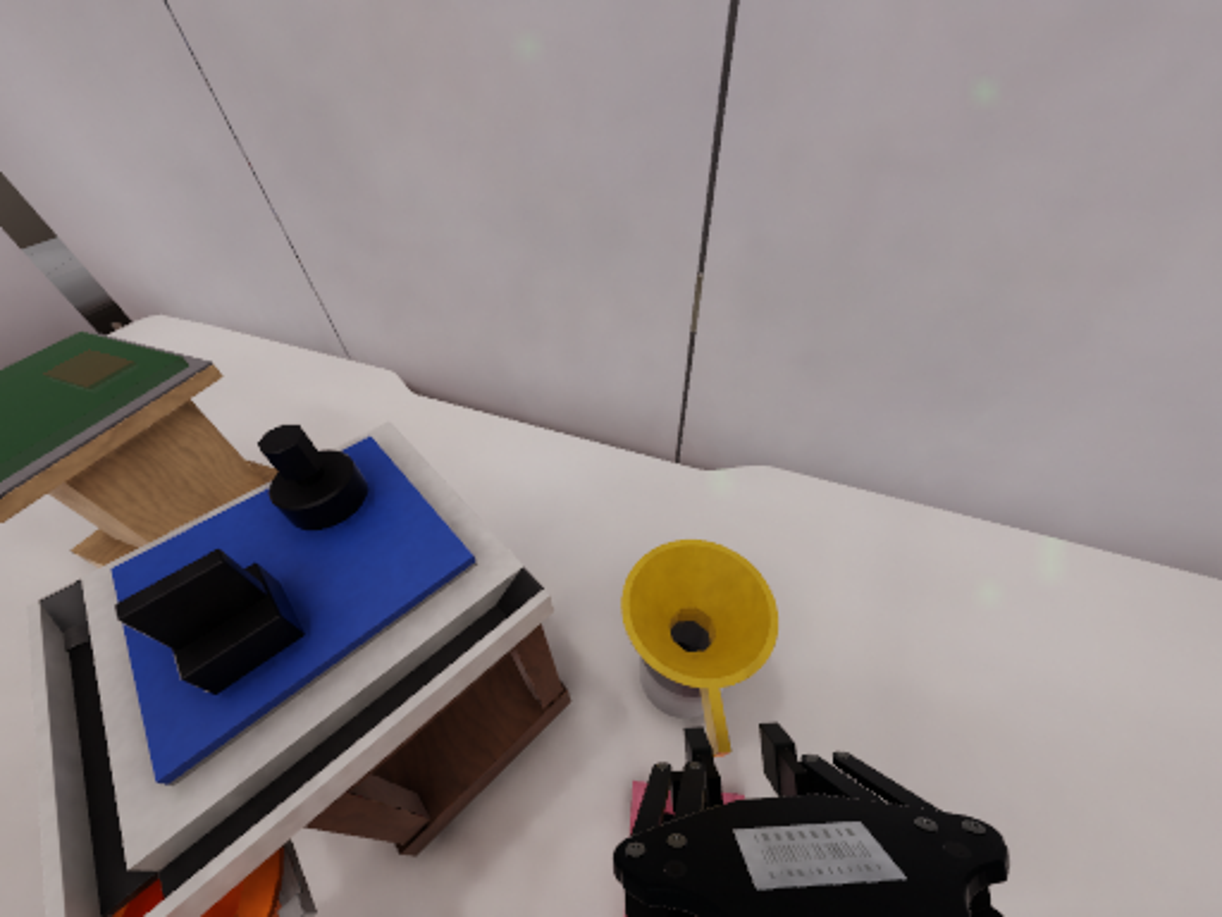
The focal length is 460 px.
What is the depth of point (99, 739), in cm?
15.2
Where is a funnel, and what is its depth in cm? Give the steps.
Position in the image: (690, 567)
Edges: (661, 673), (770, 591)
Span in pixels = √((770 - 661)² + (673 - 591)²) = 136 px
Physical span ≈ 6.6 cm
Distance = focal length · physical span / span in pixels = 460 · 6.6 / 136 = 22.3 cm
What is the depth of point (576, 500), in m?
0.38
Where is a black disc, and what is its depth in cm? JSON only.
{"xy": [340, 483], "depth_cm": 18.1}
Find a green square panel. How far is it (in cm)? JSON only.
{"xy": [106, 373], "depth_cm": 26.4}
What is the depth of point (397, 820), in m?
0.19
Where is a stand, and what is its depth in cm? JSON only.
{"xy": [390, 722], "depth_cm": 14.4}
